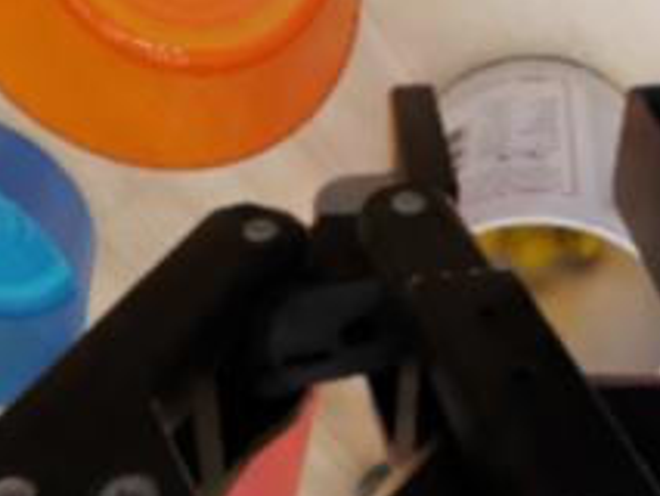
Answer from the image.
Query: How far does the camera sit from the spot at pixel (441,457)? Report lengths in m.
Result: It's roughly 0.092 metres from the lens.
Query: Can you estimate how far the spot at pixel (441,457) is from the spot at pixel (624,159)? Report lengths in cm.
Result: It comes to 9.0 centimetres.
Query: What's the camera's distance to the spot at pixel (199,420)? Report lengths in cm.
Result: It's roughly 10.6 centimetres from the lens.
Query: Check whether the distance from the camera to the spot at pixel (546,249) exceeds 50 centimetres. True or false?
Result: false
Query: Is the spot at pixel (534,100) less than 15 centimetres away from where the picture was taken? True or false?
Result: false
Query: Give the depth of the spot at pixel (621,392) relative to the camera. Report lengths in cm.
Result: 10.0 centimetres or so.
